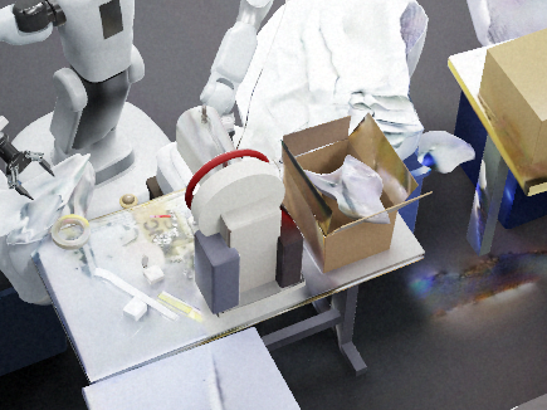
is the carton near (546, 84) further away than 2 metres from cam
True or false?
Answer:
True
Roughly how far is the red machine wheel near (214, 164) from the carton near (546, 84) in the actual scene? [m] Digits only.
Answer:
1.17
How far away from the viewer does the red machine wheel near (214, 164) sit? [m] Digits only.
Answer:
4.23
